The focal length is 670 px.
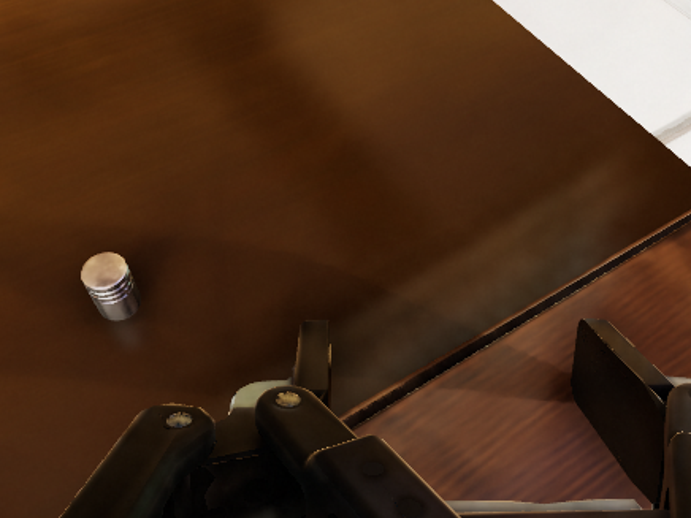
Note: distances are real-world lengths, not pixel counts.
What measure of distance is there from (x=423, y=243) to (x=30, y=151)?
0.13 m

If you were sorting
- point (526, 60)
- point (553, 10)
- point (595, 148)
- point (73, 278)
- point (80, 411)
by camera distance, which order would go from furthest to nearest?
point (553, 10)
point (526, 60)
point (595, 148)
point (73, 278)
point (80, 411)

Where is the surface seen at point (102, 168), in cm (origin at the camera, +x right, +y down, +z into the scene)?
(-7.6, -2.8, 20.6)

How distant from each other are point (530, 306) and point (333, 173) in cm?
7.2

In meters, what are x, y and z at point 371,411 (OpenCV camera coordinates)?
(0.007, 0.039, 0.172)

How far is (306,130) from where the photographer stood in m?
0.22

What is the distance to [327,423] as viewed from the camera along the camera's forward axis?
111 mm

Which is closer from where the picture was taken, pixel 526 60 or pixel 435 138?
pixel 435 138

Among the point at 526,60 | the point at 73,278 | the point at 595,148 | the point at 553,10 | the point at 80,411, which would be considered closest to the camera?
the point at 80,411

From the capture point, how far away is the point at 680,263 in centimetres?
19.2

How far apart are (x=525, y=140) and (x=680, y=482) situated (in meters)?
0.14

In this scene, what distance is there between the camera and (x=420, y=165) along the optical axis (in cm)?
21.1

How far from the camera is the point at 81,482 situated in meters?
0.15

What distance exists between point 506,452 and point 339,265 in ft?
0.22

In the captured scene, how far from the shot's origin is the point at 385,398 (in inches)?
6.72

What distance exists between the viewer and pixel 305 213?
0.652 ft

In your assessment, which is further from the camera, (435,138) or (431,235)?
(435,138)

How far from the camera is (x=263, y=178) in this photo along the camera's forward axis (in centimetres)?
20.6

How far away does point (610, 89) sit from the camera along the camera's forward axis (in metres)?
0.92

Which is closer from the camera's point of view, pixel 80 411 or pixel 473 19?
pixel 80 411

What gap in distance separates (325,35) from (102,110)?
3.32 inches

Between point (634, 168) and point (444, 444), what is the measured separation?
0.370 ft

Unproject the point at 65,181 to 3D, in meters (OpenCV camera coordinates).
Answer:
(-0.086, -0.024, 0.203)
